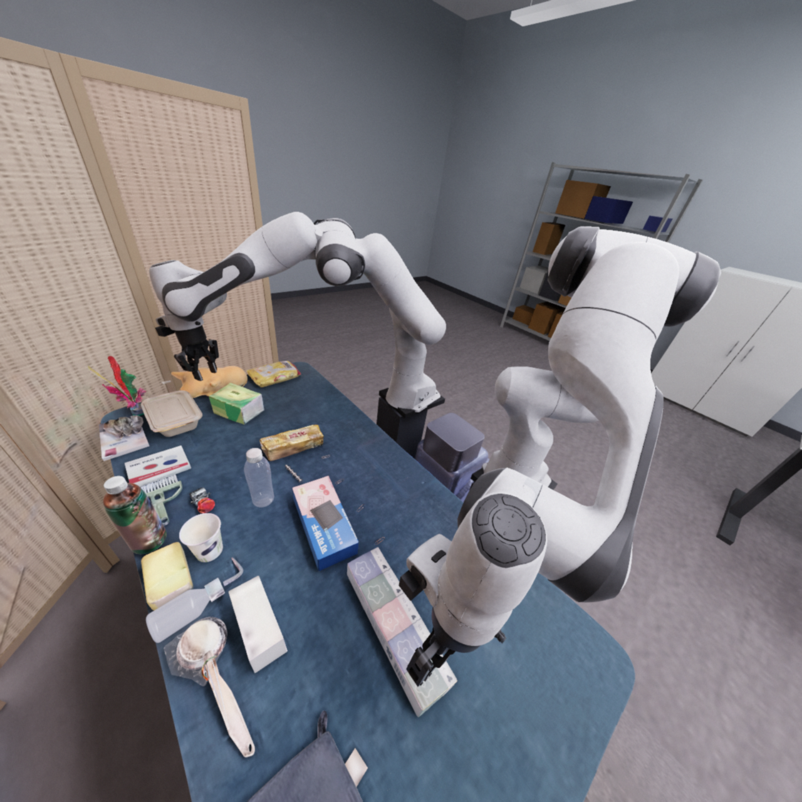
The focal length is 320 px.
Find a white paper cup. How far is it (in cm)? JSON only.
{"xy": [206, 530], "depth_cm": 72.0}
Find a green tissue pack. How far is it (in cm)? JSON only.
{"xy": [228, 401], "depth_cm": 103.0}
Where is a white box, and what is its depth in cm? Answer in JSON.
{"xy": [258, 624], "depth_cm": 56.7}
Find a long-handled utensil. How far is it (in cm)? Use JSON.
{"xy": [202, 655], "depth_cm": 54.4}
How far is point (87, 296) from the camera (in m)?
1.022
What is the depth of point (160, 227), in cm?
110.5
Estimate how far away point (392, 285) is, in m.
0.901
